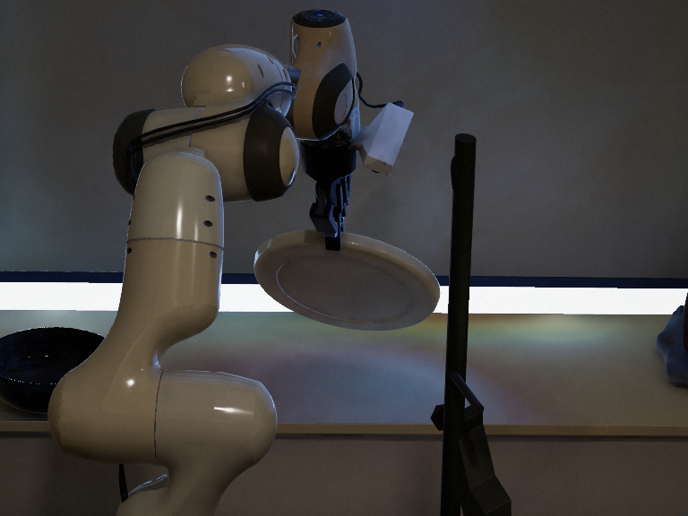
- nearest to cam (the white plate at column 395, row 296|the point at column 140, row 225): point at column 140, row 225
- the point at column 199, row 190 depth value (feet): 11.1
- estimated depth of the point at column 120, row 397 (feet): 11.0
